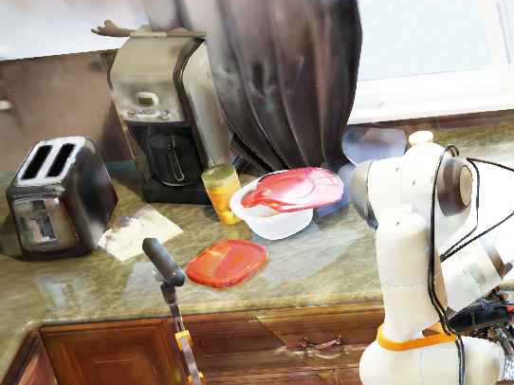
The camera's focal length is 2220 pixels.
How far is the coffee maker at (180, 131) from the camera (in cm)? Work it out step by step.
Physical span ~ 39.3 cm
Endpoints: (150, 37), (204, 204)
Span in pixels = sqrt((204 - 150)**2 + (204 - 37)**2) = 176 px
Depth = focal length * physical span / span in pixels = 2220 * 39.3 / 176 = 495.7 cm
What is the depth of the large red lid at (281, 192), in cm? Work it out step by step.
Physical span ~ 23.4 cm
Endpoints: (240, 200), (342, 181)
Span in pixels = sqrt((342 - 240)**2 + (200 - 181)**2) = 104 px
Depth = focal length * physical span / span in pixels = 2220 * 23.4 / 104 = 499.5 cm
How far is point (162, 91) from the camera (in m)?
4.877
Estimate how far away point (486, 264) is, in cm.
421.6
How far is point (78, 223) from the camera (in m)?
4.912
